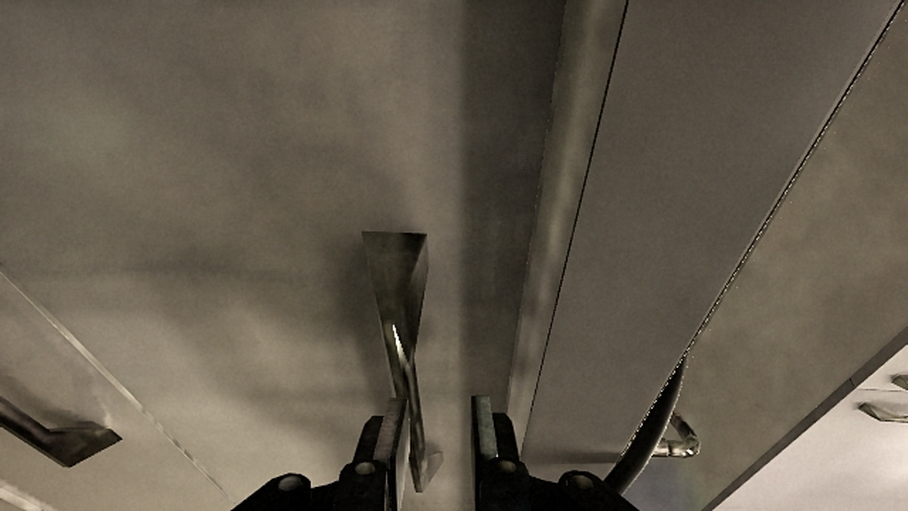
[INFO] TCP lateral offset to the surface at 121,416: 18 cm to the left.
[INFO] jaw tips to the surface at 440,480 forward along the approach axis: 11 cm.
[INFO] the surface at 219,385 lateral offset from jaws: 11 cm to the left.
[INFO] axial distance tip to the surface at 121,416: 8 cm.
[INFO] wrist-cam vertical offset from the gripper axis to the surface at 440,480: 11 cm down.
